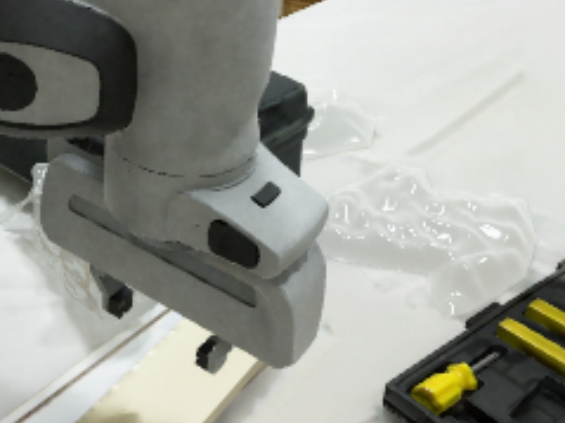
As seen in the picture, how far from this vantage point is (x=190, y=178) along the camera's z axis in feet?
1.367

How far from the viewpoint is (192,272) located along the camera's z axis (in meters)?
0.479

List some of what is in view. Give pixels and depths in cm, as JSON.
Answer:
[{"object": "crumpled clear plastic wrap", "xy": [377, 230], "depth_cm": 79.3}]

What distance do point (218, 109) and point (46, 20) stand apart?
0.097 m

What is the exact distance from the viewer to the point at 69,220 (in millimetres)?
511

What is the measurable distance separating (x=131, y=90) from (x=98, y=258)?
16.8 cm

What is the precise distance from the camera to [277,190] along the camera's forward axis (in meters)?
0.446

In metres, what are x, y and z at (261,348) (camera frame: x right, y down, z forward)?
(-0.016, 0.080, 0.476)

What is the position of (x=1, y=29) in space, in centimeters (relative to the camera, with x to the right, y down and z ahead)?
(-13.3, -8.5, 35.0)

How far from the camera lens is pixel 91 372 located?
620 mm

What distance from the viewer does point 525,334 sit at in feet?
2.181

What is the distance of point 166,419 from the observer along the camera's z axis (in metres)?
0.570

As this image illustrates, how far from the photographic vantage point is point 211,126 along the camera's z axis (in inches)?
15.95
